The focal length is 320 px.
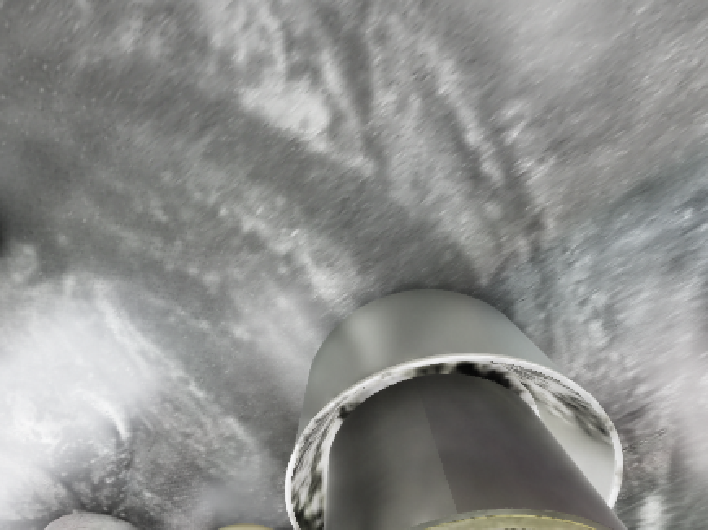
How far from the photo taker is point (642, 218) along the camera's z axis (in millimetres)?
142

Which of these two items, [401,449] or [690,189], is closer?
[401,449]

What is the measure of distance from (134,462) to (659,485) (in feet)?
1.048

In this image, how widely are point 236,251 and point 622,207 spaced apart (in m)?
0.172

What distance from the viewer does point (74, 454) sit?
0.176 m

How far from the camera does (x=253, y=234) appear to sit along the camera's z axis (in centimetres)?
14.4

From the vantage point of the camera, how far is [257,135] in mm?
133

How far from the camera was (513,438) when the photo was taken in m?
0.082

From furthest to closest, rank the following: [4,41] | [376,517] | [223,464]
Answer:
[223,464] > [4,41] > [376,517]

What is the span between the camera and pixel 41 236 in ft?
0.471

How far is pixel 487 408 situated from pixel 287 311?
3.84 inches

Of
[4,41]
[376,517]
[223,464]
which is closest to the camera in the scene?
[376,517]

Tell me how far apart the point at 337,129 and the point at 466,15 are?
0.060 meters

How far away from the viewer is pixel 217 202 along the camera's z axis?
0.140 m

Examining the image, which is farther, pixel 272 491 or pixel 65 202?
pixel 272 491

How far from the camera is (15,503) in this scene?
0.186 m

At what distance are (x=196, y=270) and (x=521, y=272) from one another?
0.499 ft

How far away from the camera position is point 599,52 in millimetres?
127

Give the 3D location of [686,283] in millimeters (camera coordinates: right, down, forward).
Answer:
(156, 11, 150)

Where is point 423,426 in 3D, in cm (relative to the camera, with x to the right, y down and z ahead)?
(2.0, 4.7, 8.7)

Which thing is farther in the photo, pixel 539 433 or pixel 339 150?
pixel 339 150

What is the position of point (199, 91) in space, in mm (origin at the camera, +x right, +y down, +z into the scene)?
(-61, -66, 130)

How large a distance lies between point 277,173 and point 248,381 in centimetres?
10.7
